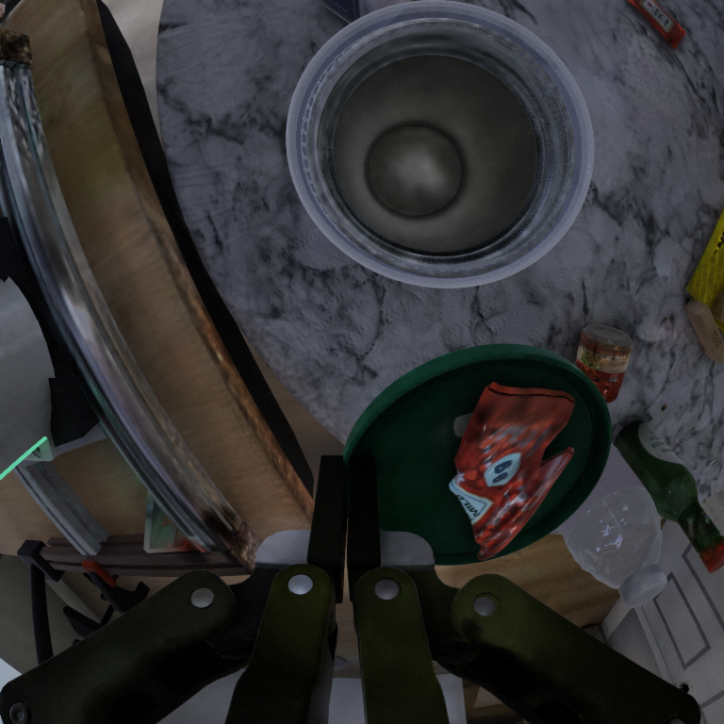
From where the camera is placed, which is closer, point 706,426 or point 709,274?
point 709,274

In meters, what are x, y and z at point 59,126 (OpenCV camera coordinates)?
(-0.228, -0.177, 0.175)

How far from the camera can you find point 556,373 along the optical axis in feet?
0.30

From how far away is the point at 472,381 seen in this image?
0.09m

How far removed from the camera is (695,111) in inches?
7.20

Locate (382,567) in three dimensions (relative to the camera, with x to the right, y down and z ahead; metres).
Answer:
(0.004, 0.041, 0.066)

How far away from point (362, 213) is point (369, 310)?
0.13 meters

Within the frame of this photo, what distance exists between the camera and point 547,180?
12.3cm

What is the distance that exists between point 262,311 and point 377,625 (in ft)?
0.85

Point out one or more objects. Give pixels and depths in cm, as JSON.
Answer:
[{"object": "wooden block", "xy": [705, 320], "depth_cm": 23.7}, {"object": "round container", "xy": [399, 123], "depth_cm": 20.6}, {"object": "small jar", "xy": [605, 361], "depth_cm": 24.2}, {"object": "yellow packaging", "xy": [716, 238], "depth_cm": 22.3}, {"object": "red packet", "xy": [510, 457], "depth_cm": 9.2}]

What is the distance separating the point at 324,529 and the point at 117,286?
244 mm

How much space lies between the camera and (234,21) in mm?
188

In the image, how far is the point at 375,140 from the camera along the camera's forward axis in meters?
0.21

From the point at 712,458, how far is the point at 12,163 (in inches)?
30.95

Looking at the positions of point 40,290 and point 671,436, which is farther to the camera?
point 671,436

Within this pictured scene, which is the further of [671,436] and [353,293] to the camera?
[671,436]

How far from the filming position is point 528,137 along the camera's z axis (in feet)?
0.42

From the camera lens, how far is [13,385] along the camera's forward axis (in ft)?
0.53
